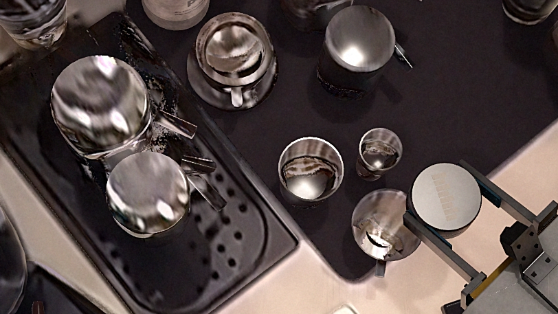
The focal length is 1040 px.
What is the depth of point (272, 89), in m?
1.045
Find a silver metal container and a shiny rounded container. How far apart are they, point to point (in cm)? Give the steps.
Silver metal container: at (136, 195), depth ≈ 93.1 cm
Shiny rounded container: at (219, 75), depth ≈ 98.9 cm
Difference in the image plane ≈ 13.5 cm
Depth difference = 98.9 - 93.1 = 5.8 cm
Total distance = sqrt(difference in the image plane^2 + depth difference^2) = sqrt(13.5^2 + 5.8^2) = 14.7 cm
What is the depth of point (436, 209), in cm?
93.4
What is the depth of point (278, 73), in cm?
105.8
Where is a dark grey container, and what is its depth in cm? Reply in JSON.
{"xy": [343, 59], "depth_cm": 97.6}
